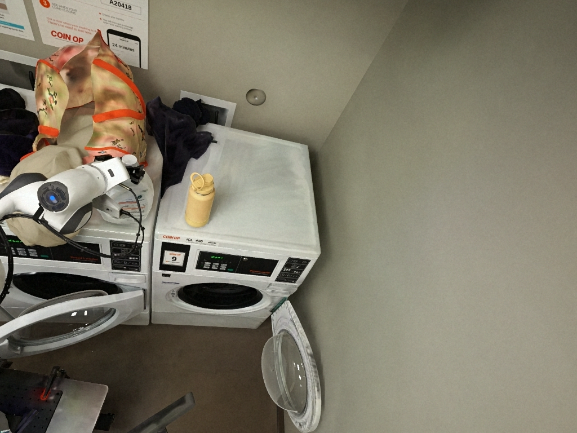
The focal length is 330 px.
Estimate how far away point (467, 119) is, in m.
0.957
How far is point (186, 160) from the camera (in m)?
1.422
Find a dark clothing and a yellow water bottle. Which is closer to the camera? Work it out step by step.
Dark clothing: at (164, 128), depth ≈ 136.4 cm
Yellow water bottle: at (200, 205), depth ≈ 116.7 cm
Depths: 116.7 < 136.4
Answer: yellow water bottle
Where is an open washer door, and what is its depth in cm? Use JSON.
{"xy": [296, 382], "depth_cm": 150.4}
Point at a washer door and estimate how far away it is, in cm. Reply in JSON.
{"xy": [97, 316], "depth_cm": 163.2}
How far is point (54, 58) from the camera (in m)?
1.111
